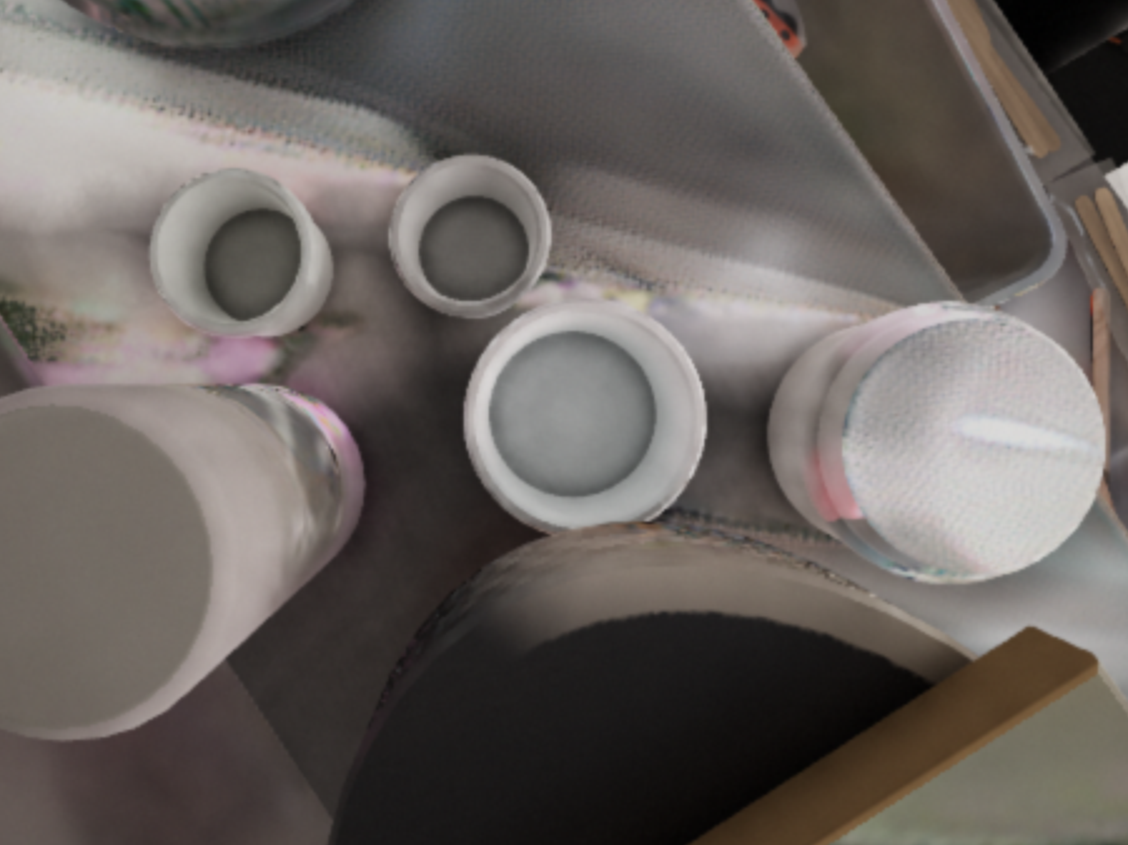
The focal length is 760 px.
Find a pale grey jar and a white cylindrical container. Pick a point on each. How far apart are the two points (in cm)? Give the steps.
Pale grey jar: at (41, 565), depth ≈ 15.0 cm
White cylindrical container: at (978, 450), depth ≈ 21.7 cm
Offset across the image ≈ 23.0 cm
Depth offset = 21.7 − 15.0 = 6.7 cm
Straight-line distance = √(offset across the image² + depth offset²) = √(23.0² + 6.7²) = 24.0 cm
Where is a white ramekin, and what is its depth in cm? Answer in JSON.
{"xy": [592, 445], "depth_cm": 26.8}
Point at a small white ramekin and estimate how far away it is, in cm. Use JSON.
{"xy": [475, 262], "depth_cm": 27.1}
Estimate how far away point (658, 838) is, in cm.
15.8
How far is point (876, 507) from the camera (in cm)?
21.8
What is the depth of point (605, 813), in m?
0.159
